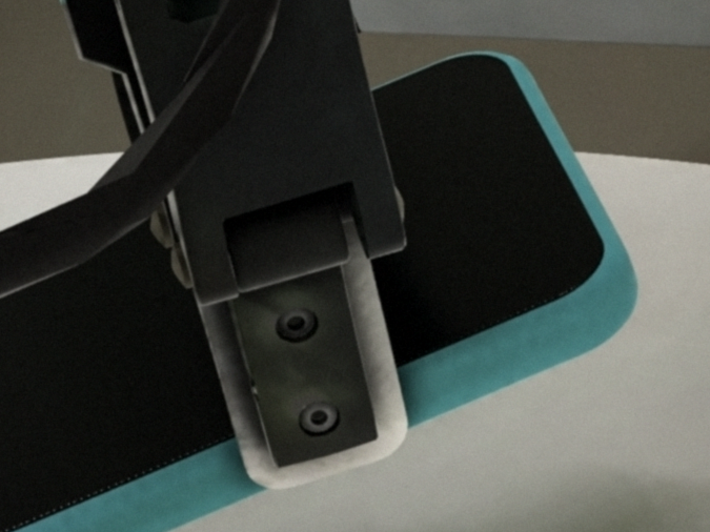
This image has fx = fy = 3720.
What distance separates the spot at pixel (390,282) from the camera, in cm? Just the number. 49.8
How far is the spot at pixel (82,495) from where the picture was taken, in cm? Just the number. 48.3
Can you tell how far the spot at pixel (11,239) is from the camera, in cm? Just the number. 32.4
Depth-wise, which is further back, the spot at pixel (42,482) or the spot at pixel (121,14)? spot at pixel (42,482)
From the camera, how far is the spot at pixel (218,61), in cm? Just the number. 34.4
